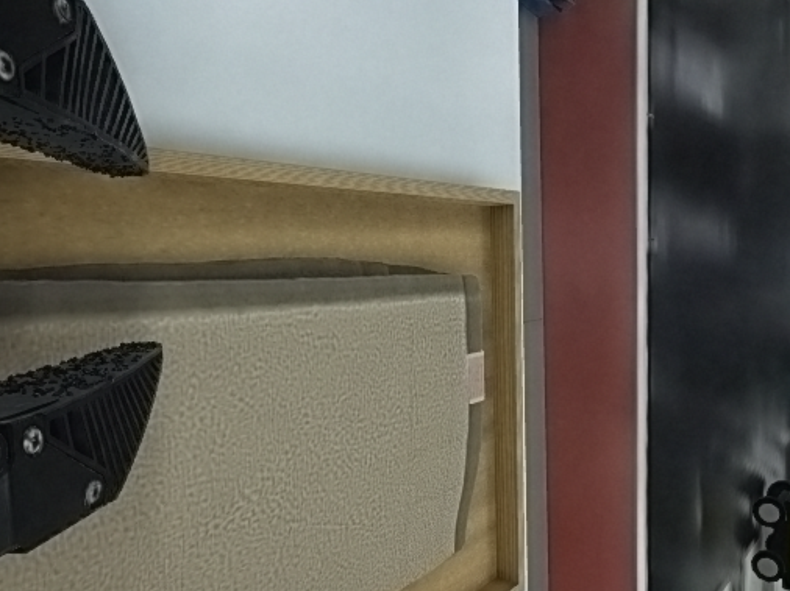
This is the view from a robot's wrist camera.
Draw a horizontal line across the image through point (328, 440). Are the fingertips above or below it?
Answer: above
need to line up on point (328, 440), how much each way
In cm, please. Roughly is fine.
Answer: right: 3 cm, down: 8 cm
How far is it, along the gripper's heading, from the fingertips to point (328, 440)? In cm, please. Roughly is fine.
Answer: 9 cm
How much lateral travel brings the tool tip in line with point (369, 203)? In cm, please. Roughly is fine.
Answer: right: 4 cm
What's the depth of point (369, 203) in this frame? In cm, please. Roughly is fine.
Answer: 34 cm
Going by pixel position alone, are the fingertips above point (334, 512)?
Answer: yes
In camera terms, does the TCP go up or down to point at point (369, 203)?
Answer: up
